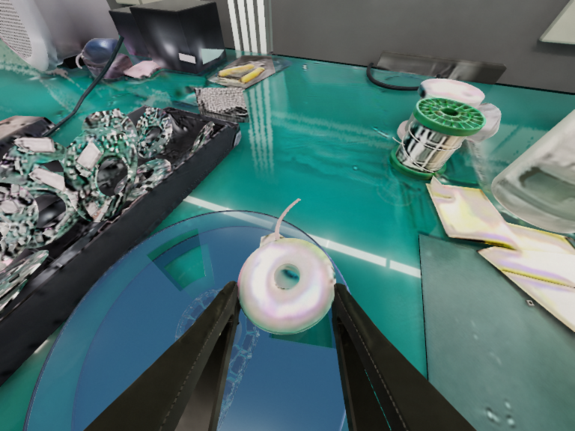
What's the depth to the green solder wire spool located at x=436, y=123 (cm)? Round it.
18 centimetres
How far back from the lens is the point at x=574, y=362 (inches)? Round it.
5 inches
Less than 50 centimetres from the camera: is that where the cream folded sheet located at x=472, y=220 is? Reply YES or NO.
YES
